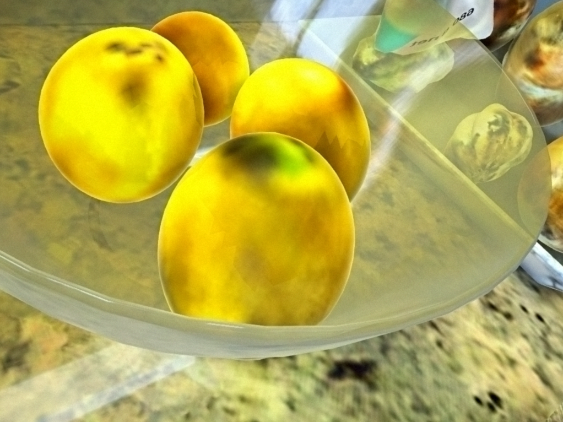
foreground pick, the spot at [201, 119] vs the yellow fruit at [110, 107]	the yellow fruit at [110, 107]
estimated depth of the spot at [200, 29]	9 in
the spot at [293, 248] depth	7 in
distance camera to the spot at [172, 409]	8 in
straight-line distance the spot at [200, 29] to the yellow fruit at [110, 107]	3 in
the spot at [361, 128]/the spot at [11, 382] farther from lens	the spot at [361, 128]
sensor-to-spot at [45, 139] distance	8 in
